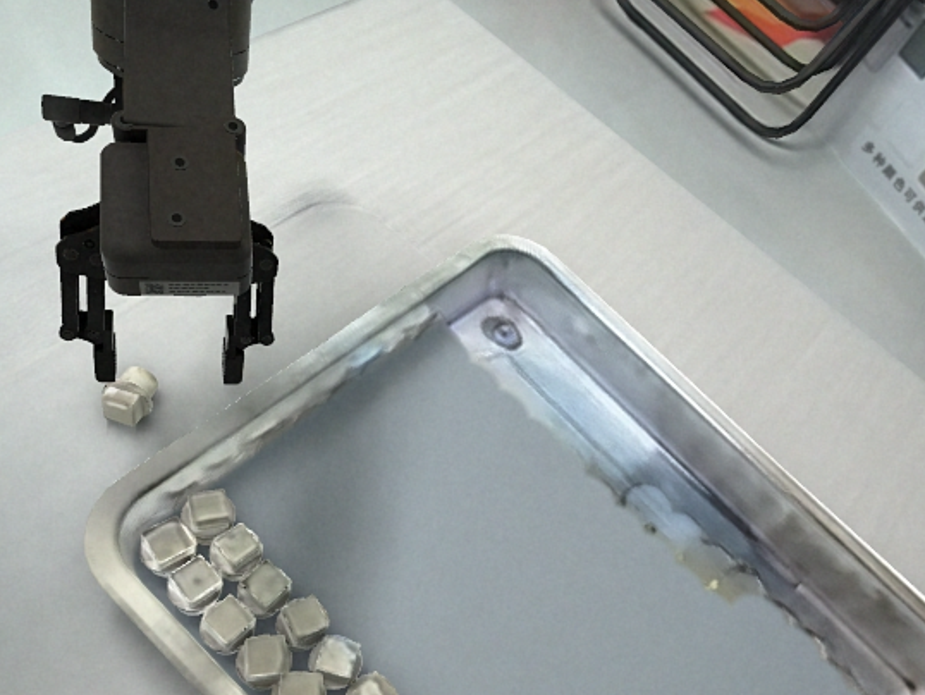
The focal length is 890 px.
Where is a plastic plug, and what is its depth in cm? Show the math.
Position in the image: (134, 387)
Edges: (120, 422), (136, 366)
Apparent size = √((136 - 120)² + (422 - 366)²) = 58 px
True size ≈ 3.3 cm
Distance from the camera = focal length × true size / apparent size = 890 × 3.3 / 58 = 50.6 cm
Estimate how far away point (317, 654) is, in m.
0.446
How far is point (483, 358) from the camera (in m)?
0.595
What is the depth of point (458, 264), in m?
0.568
